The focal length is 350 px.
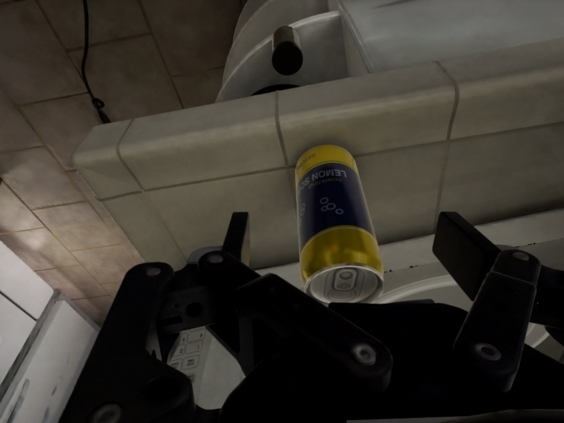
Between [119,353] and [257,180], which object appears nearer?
[119,353]

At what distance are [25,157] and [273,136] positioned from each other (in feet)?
5.104

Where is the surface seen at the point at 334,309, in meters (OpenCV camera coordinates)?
(0.014, 0.027, 0.096)

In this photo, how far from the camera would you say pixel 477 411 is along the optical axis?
6.8 centimetres

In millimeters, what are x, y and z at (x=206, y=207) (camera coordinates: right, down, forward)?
(-84, -5, 388)

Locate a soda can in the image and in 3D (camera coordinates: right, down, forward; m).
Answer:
(333, 206), at (0.039, -0.004, 0.262)

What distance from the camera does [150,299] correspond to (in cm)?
9.4

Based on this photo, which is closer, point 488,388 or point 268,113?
point 488,388

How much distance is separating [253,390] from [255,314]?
2.1 centimetres

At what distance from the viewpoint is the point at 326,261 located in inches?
9.12

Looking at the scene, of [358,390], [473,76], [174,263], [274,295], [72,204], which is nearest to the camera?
[358,390]

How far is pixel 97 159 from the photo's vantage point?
338 millimetres

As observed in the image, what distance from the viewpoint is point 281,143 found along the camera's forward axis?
329 mm

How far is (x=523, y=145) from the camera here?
13.20 inches

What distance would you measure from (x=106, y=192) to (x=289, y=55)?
1.012 feet

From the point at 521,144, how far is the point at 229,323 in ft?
1.127

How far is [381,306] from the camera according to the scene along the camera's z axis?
0.098 meters

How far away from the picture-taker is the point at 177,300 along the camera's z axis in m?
0.107
